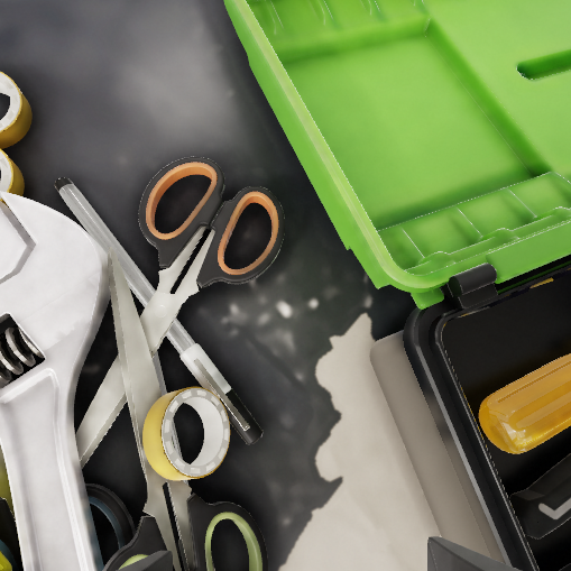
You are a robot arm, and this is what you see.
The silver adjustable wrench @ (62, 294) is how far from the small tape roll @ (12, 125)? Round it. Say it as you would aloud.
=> three inches
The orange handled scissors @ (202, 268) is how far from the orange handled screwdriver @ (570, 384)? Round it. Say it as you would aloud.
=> seven inches
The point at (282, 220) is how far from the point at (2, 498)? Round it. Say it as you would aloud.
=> six inches
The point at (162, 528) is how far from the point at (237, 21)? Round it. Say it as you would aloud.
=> nine inches
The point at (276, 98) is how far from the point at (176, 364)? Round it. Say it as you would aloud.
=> five inches
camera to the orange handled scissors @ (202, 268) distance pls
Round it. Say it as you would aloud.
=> eight inches
